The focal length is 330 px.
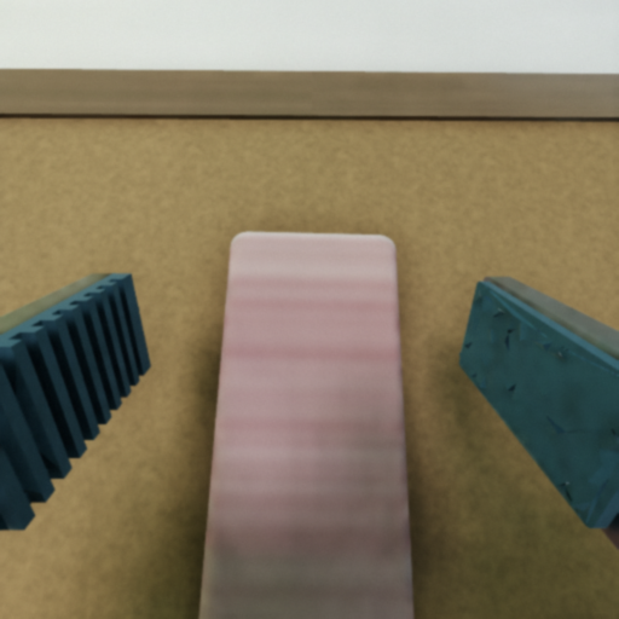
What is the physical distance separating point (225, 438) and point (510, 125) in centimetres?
17.3

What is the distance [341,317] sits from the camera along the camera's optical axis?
0.097 metres

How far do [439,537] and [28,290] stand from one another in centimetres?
17.1

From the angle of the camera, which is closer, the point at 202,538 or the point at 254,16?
the point at 202,538

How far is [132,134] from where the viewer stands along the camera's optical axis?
0.142 m

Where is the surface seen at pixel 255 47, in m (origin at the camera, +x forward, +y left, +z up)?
(0.170, 0.028, 0.136)

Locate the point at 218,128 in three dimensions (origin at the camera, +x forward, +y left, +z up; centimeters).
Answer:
(14.3, 4.0, 7.9)

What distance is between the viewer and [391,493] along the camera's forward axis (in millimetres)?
85

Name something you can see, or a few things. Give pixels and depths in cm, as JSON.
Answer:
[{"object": "eraser", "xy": [287, 320], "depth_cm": 9.6}]

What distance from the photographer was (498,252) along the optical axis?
13.1 cm

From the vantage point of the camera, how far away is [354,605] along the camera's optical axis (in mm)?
79

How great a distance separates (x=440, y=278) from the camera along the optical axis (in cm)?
12.8

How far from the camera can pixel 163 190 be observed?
0.444ft

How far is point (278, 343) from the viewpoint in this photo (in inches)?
3.71

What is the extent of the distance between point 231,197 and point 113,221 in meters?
0.048

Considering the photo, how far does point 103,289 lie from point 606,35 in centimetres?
27.0

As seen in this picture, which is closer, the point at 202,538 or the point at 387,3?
the point at 202,538

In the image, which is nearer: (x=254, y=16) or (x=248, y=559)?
(x=248, y=559)
